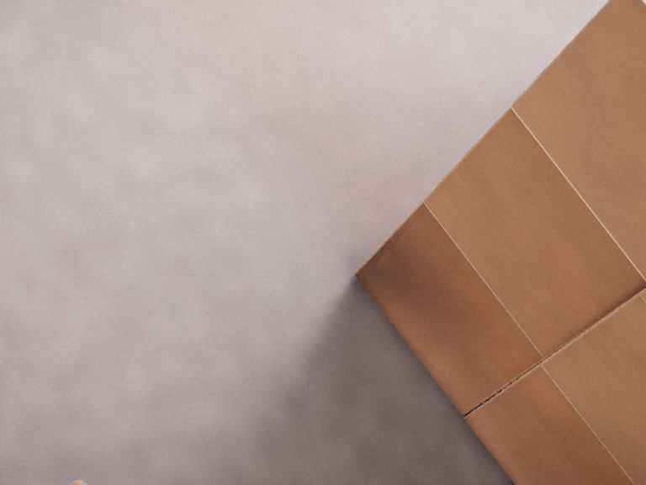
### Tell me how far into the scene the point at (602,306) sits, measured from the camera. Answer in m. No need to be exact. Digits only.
1.4

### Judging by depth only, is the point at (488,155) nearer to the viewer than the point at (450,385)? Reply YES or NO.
YES

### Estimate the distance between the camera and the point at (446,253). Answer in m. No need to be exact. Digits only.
1.5

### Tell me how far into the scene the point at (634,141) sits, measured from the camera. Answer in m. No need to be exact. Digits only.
1.2

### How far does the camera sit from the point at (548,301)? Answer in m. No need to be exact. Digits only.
1.4

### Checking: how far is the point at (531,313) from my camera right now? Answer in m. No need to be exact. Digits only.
1.5

